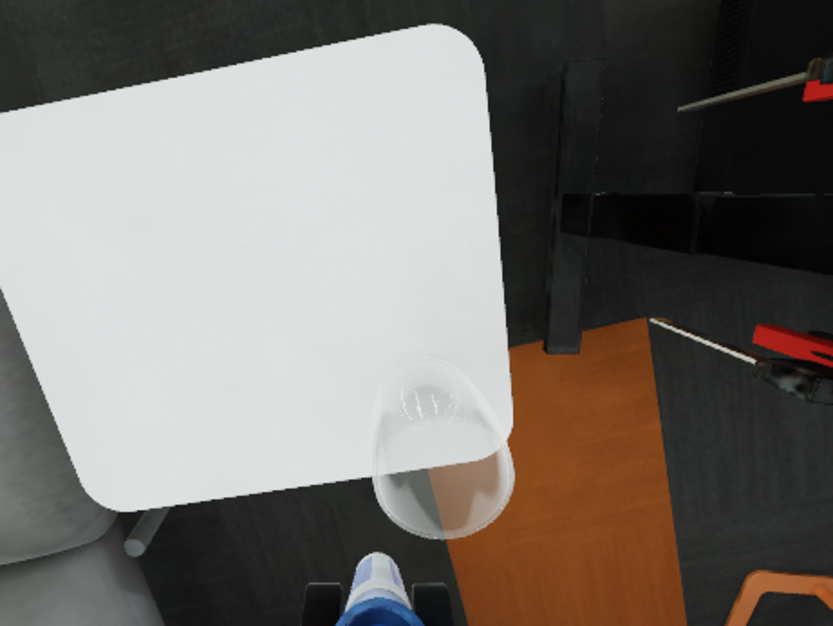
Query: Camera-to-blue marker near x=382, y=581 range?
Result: about 96 mm
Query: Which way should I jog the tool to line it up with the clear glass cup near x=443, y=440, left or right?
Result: right
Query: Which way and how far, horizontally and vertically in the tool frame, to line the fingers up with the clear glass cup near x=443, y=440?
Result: right 59 mm / down 122 mm
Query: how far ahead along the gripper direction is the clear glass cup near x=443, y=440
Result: about 215 mm
